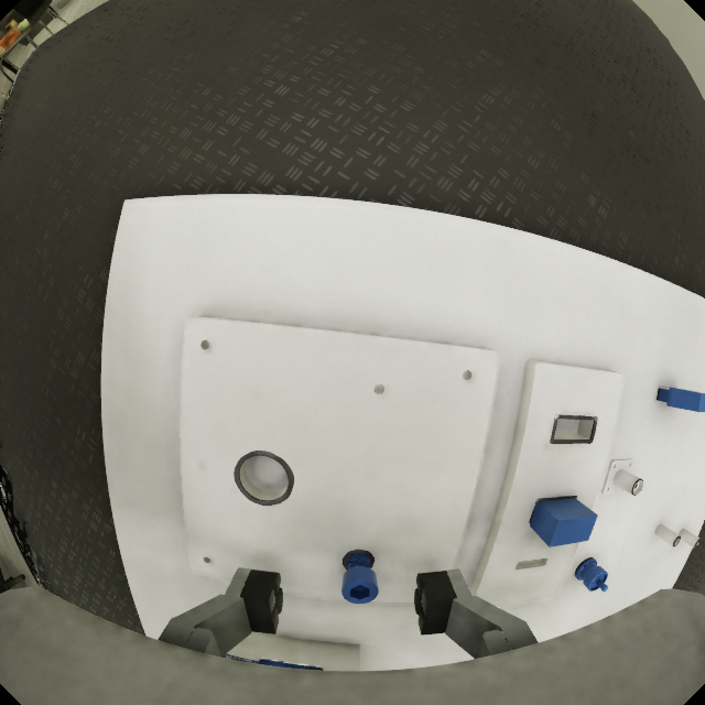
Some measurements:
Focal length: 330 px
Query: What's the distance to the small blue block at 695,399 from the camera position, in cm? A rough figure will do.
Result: 9 cm.
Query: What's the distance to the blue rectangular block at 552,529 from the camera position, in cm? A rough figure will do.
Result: 10 cm.
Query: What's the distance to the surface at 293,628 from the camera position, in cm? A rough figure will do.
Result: 12 cm.
